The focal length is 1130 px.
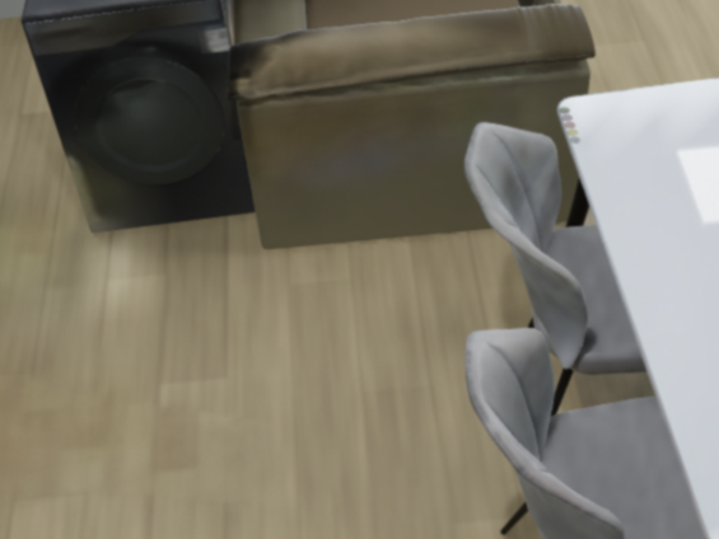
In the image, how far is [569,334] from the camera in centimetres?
256.7

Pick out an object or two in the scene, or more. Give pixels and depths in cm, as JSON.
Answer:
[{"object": "chair", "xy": [607, 459], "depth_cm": 241.1}]

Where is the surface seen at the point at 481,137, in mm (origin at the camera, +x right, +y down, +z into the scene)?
(273, -292, 2521)

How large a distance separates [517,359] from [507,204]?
1.582ft

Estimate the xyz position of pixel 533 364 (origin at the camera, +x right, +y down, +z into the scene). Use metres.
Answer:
(0.350, 0.190, 2.275)

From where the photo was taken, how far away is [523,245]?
2.37 metres

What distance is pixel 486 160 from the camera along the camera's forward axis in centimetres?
250.6

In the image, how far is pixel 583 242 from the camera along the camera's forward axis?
2.83 metres

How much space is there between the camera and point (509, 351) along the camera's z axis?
2.20 m

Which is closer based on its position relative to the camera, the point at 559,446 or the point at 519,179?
the point at 559,446

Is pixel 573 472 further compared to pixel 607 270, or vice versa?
pixel 607 270

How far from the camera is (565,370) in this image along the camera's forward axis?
108.56 inches

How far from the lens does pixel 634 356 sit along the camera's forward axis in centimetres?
260.1

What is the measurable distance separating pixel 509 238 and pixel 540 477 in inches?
23.03

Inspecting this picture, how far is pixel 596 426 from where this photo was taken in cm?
247.0

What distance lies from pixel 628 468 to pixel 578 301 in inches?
14.33

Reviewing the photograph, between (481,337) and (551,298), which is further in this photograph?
(551,298)

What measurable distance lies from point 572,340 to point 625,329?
0.15 meters
